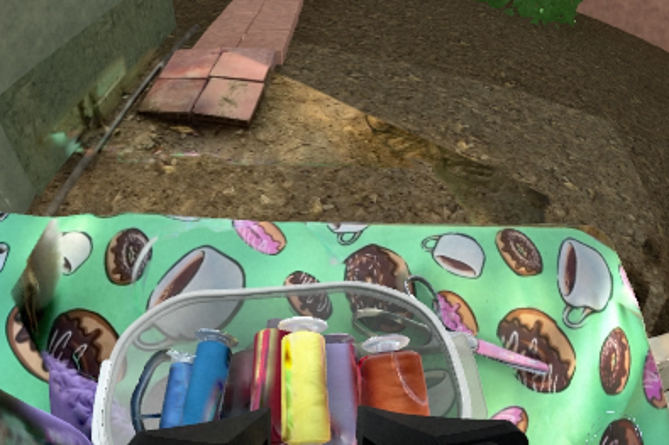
Does the slim blue cylinder at (x=178, y=378) appear on the left or right relative to the tool tip? Reply in plain English. Answer: Hmm, left.
Current distance from fingertips to the blue cylinder at (x=193, y=412), in centimetres? Reply in plain English. Answer: Estimated at 5.9 cm.
Tell me how far the end effector's fingertips are from the yellow thread spool at (x=312, y=398). I need it in centimetres. Reply in plain English. Answer: The gap is 1.7 cm.
Is the point at (x=193, y=379) left or right of the robot hand? Reply in plain English. Answer: The point at (x=193, y=379)? left.
